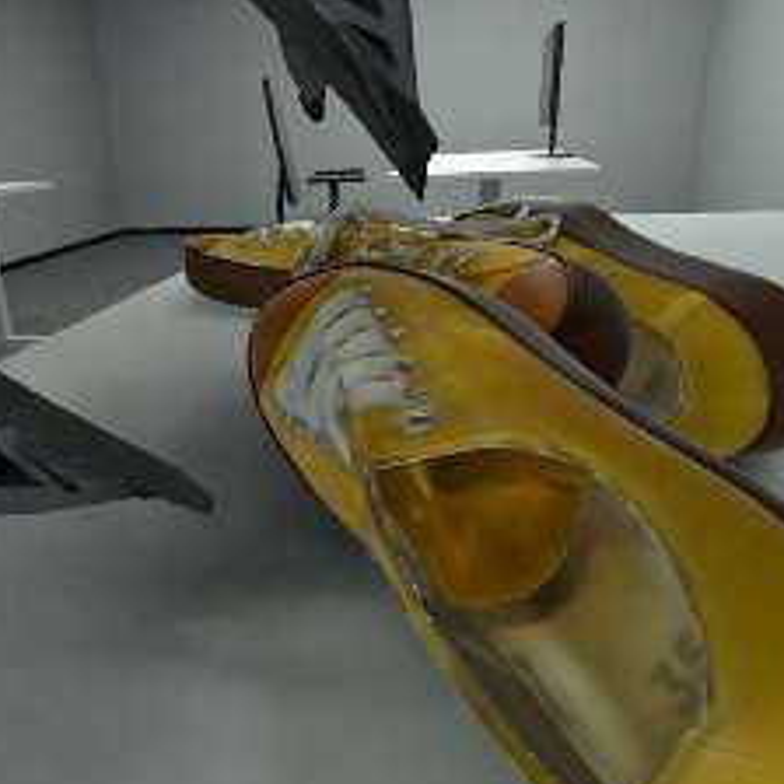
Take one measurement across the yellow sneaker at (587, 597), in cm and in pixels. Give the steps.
Actual span ≈ 6.2 cm
Endpoints: (486, 732), (700, 448)
Apparent span = sqrt((700 - 486)^2 + (732 - 448)^2) = 356 px
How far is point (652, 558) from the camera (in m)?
0.140
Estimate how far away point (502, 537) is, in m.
0.138
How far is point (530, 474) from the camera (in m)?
0.140
